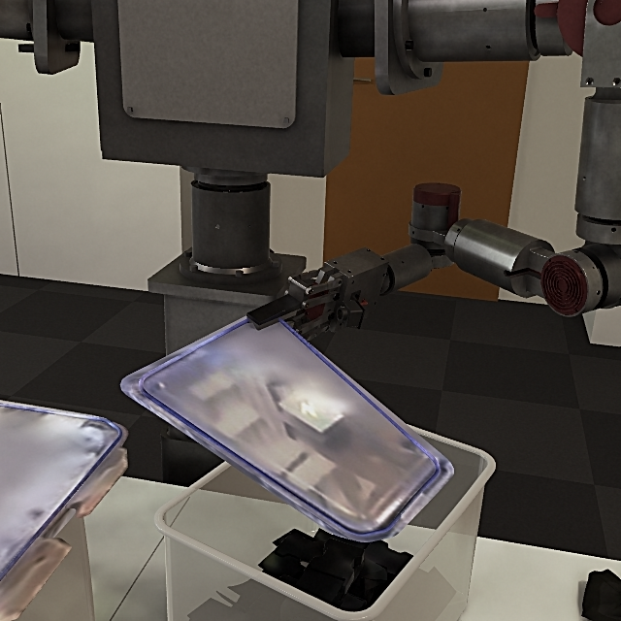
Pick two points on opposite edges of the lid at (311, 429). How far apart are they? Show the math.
True span ≈ 28.0 cm
Edge pixels: (186, 345), (424, 506)
Span in pixels = sqrt((424 - 186)^2 + (506 - 345)^2) = 287 px
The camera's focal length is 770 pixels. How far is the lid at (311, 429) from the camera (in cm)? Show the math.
Depth = focal length * true span / span in pixels = 770 * 28.0 / 287 = 75.1 cm
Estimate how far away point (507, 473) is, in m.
2.41
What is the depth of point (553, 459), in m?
2.50
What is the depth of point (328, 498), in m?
0.65
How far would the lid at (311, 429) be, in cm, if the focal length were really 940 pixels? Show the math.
Depth = focal length * true span / span in pixels = 940 * 28.0 / 287 = 91.7 cm
